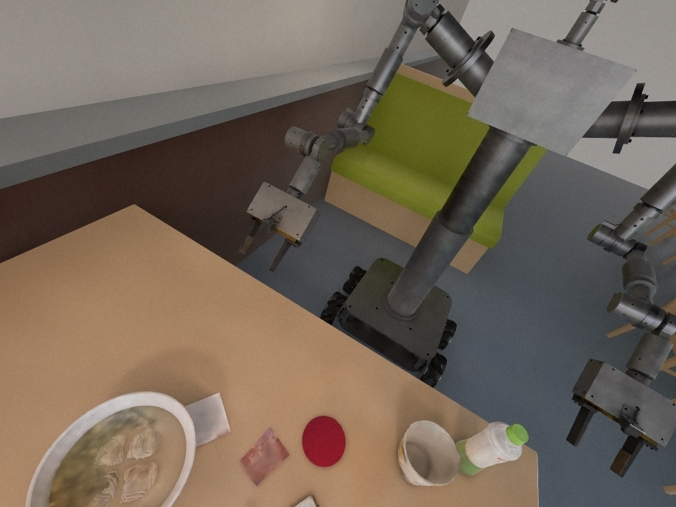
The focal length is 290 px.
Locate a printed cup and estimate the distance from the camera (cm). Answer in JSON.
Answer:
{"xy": [434, 450], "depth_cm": 62.6}

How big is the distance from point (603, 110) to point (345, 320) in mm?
1243

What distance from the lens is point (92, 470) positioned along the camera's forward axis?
448mm

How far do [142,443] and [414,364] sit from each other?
1.220m

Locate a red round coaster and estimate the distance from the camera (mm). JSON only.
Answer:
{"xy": [323, 436], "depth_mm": 620}

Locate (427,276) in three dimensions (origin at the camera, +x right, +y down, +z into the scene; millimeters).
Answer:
(385, 101, 1262)

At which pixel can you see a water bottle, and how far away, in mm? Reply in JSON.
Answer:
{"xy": [487, 444], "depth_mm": 559}

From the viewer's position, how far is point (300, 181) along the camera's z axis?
675 mm

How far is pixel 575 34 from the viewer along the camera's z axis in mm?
728

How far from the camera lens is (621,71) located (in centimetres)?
67.8

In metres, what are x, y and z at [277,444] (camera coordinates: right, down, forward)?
(-0.123, 0.387, 0.592)

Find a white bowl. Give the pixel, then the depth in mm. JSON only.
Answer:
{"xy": [76, 449], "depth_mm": 460}

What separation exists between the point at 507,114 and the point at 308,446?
0.978 meters

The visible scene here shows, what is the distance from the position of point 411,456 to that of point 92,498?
561mm

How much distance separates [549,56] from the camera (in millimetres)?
721

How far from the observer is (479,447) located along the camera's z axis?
1.910 ft

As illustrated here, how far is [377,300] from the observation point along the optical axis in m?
1.509

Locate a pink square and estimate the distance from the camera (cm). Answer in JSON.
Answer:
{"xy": [257, 456], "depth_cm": 57.0}

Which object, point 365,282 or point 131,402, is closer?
point 131,402

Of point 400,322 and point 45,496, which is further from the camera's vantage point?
point 400,322

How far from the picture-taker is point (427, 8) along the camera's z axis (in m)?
0.759

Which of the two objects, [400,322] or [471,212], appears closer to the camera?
[471,212]
